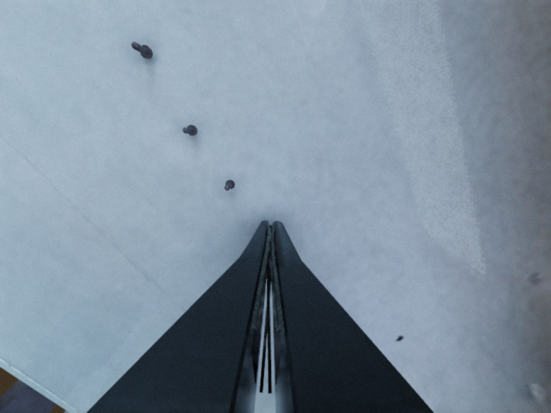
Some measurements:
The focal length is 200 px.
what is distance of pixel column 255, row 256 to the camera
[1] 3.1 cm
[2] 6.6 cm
[2]
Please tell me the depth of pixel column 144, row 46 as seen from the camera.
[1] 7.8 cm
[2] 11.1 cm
[1]
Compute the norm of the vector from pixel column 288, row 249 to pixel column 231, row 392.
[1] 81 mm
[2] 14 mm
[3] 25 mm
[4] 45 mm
[4]
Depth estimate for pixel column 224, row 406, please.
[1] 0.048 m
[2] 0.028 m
[2]
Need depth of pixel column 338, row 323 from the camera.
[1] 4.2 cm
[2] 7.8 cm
[1]
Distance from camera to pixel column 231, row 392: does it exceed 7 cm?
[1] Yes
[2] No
[2]
